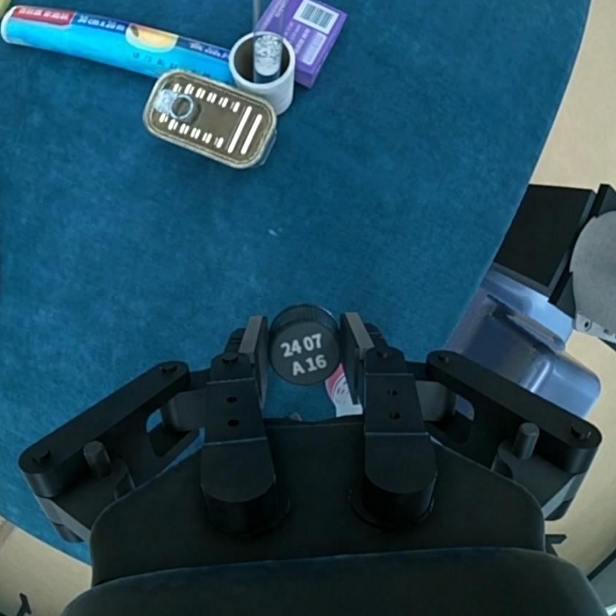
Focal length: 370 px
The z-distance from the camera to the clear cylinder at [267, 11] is 0.158m.
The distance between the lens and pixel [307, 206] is 0.345m.
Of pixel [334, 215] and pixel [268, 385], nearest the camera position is pixel [334, 215].
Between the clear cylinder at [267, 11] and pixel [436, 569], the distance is 0.230m.
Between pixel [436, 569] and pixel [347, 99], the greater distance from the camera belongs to pixel [347, 99].
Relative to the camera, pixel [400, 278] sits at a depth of 0.374m.
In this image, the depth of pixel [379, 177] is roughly 0.339m.
